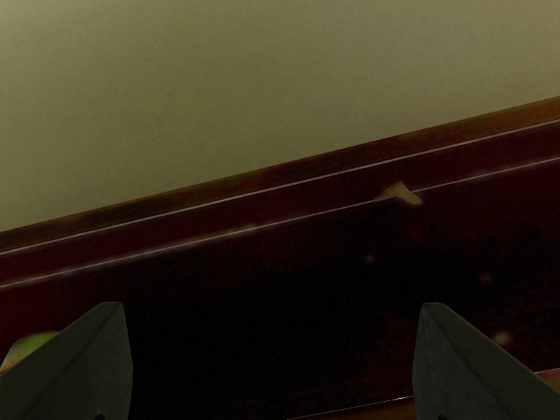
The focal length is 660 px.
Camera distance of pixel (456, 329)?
Its depth is about 7.8 cm.

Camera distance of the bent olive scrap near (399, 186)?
Its depth is about 47.0 cm.

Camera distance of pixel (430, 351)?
Its depth is about 8.4 cm.

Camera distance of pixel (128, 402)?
Its depth is about 9.3 cm.

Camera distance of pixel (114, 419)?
Its depth is about 8.5 cm.

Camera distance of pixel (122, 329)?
Its depth is about 8.9 cm.

